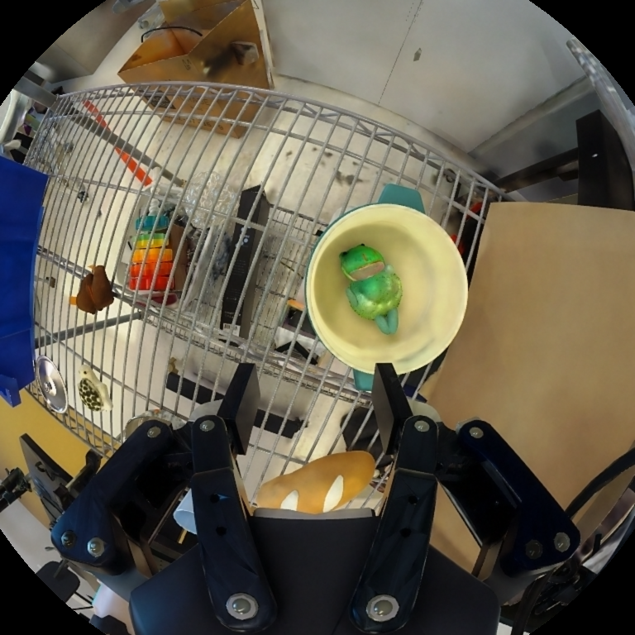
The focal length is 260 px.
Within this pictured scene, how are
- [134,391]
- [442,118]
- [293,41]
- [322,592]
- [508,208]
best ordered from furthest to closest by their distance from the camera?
[442,118]
[293,41]
[134,391]
[508,208]
[322,592]

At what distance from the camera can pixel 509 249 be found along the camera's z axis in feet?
0.660

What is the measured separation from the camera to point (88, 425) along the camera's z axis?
40.97 inches

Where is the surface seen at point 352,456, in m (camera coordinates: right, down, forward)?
(0.036, 0.144, 0.243)

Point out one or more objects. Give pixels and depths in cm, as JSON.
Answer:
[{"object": "silver lid", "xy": [55, 390], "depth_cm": 24.7}, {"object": "green frog toy", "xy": [374, 289], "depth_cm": 20.5}]

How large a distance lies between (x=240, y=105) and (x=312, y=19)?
0.414 meters

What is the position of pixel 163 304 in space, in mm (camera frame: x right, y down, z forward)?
(-158, -13, 238)

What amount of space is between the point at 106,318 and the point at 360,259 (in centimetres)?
28.9

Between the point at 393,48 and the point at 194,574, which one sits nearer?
the point at 194,574

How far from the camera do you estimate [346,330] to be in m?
0.241

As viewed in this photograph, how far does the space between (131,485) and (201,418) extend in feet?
0.110

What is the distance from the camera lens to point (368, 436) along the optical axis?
0.940 metres

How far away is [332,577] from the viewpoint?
3.5 centimetres

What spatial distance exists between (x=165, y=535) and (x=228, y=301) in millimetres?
611

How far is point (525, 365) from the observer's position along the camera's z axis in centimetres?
17.3

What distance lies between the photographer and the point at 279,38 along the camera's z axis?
0.563 meters

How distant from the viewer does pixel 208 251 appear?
29.62 inches

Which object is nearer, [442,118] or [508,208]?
[508,208]
